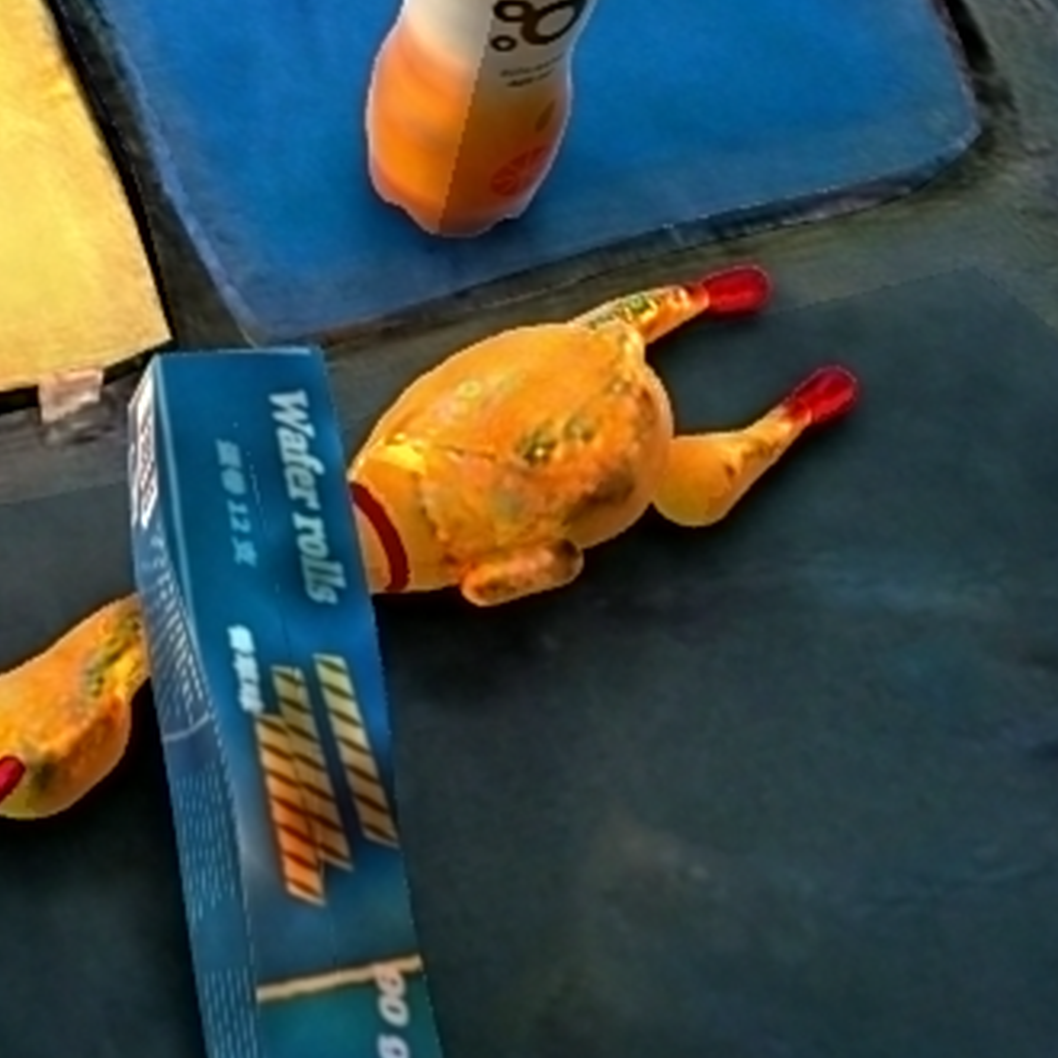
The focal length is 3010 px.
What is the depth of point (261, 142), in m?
1.013
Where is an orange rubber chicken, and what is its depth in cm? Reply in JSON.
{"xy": [517, 411], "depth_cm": 89.0}
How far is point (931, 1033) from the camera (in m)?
0.864
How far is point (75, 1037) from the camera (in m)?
0.840
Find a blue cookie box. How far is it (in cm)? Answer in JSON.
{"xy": [267, 921], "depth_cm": 80.1}
